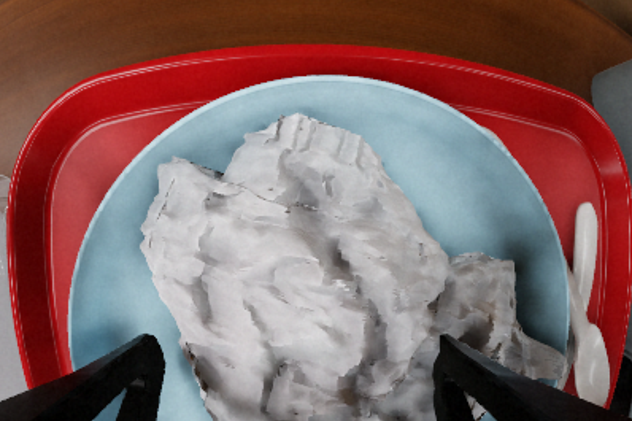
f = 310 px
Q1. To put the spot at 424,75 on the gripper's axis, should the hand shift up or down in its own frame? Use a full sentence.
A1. In the tool frame, pointing straight at the spot at 424,75 requires the gripper to move up.

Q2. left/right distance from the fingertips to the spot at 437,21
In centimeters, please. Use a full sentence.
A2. The side offset from the fingertips to the spot at 437,21 works out to 6.8 centimeters right.

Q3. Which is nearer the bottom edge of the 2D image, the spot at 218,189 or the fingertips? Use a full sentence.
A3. The fingertips are nearer the bottom of the 2D image than the spot at 218,189.

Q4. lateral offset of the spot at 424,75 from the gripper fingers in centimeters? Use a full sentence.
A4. The lateral offset of the spot at 424,75 from the gripper fingertips is 4.8 centimeters right.

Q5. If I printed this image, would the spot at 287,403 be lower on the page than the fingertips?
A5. Yes.

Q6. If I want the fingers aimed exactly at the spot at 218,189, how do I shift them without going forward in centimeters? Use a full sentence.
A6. Lining the jaws up with the spot at 218,189 requires a translation of 1.9 centimeters left and 5.1 centimeters up.

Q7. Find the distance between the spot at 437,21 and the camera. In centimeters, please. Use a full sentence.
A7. The spot at 437,21 appears at a camera distance of 11.1 centimeters.

